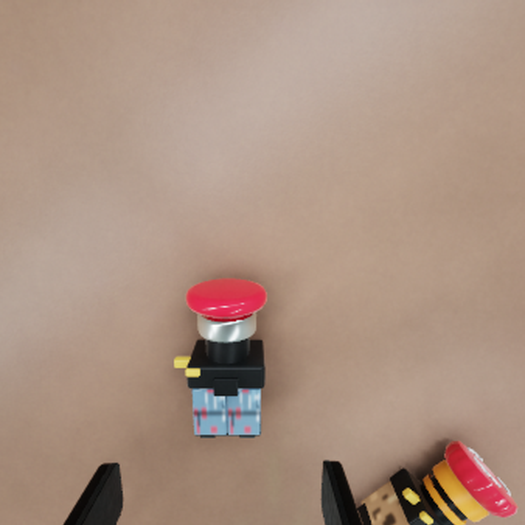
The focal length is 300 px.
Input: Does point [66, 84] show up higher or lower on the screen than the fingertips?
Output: Higher.
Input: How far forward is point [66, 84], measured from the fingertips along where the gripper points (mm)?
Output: About 64 mm.
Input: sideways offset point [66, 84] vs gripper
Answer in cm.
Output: Left by 8.1 cm.
